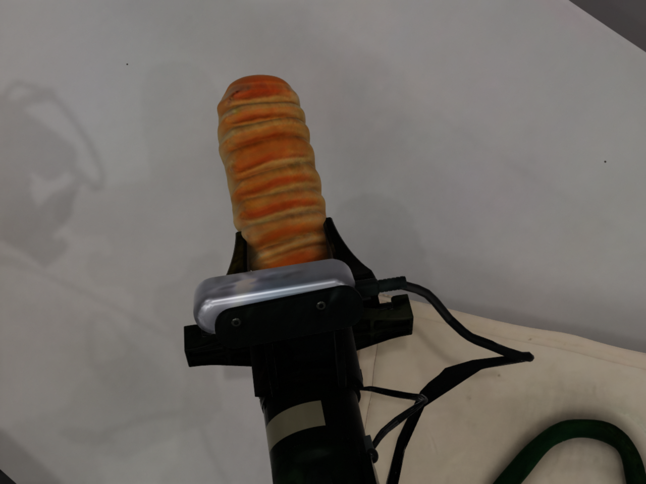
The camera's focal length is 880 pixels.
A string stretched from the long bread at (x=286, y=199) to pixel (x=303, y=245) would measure 3.3cm.
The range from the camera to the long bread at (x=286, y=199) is 59.4cm.
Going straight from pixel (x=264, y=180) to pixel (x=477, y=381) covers 24.9cm.
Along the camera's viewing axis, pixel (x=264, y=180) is 59.7cm out.
